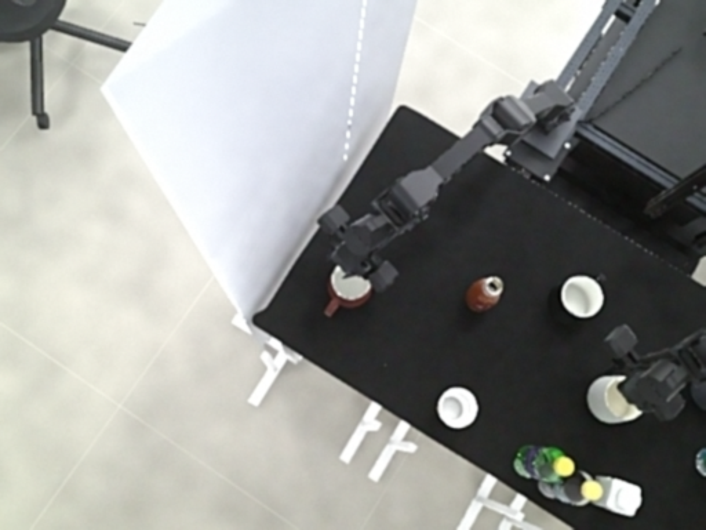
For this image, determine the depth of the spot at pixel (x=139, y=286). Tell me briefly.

Roughly 8 feet.

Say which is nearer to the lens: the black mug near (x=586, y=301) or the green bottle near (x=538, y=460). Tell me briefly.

The green bottle is nearer the lens.

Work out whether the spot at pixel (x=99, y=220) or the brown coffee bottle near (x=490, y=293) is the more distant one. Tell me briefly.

The spot at pixel (x=99, y=220) lies farther out.

